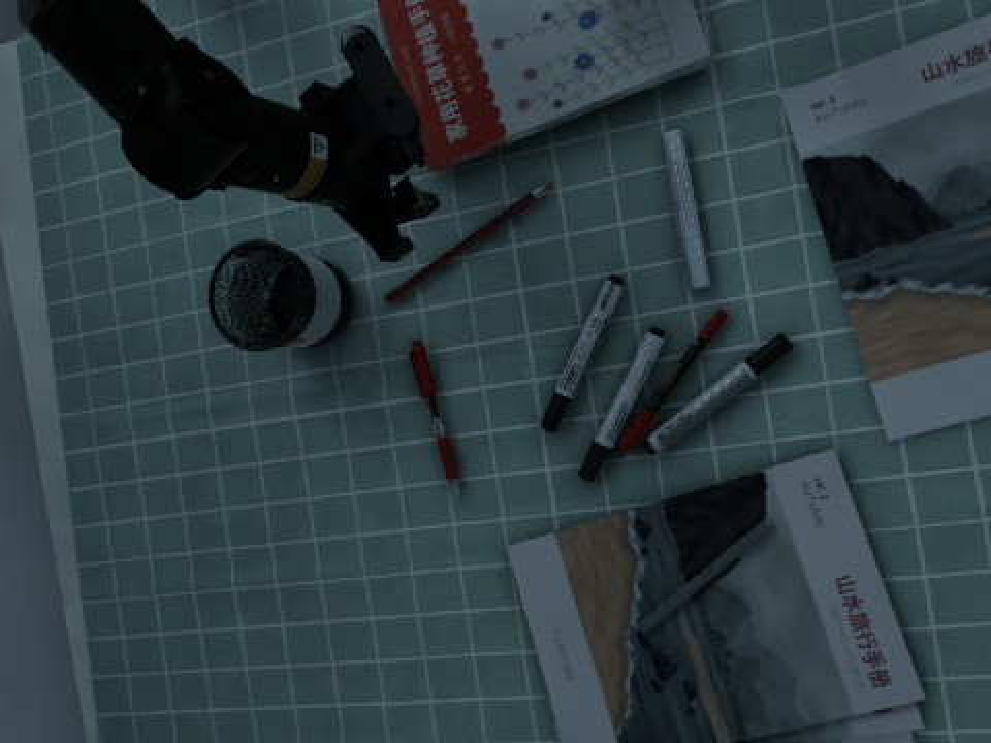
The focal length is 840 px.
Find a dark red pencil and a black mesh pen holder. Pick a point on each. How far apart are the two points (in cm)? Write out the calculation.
Dark red pencil: pixel (426, 273), depth ≈ 74.7 cm
Black mesh pen holder: pixel (327, 306), depth ≈ 72.6 cm
Offset in the image plane ≈ 8.9 cm
Depth offset = 74.7 - 72.6 = 2.1 cm
Straight-line distance = √(offset in the image plane² + depth offset²) = √(8.9² + 2.1²) = 9.1 cm
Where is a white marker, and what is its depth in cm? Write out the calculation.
Position in the image: (686, 205)
Edges: (681, 177), (701, 286)
Span in pixels = √((701 - 681)² + (286 - 177)²) = 111 px
Actual span ≈ 9.0 cm
Depth = focal length · actual span / span in pixels = 840 · 9.0 / 111 = 68.1 cm
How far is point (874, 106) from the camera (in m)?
0.642
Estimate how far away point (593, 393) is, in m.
0.712
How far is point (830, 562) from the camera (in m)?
0.649
